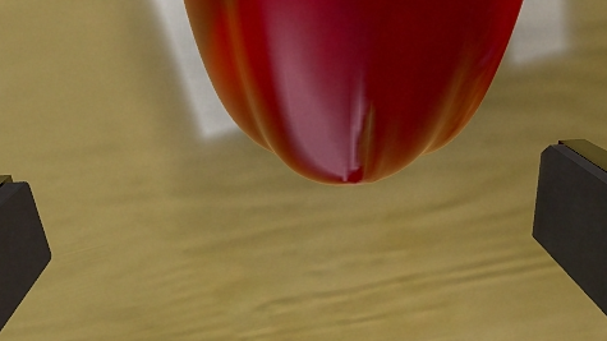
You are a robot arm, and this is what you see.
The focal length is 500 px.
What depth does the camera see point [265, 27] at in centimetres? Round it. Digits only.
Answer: 9
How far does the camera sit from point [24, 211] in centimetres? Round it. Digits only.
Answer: 7
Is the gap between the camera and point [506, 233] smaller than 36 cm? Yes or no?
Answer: yes
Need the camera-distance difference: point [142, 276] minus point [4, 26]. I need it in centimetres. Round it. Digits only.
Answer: 3
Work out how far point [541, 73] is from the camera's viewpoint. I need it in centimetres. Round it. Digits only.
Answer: 17
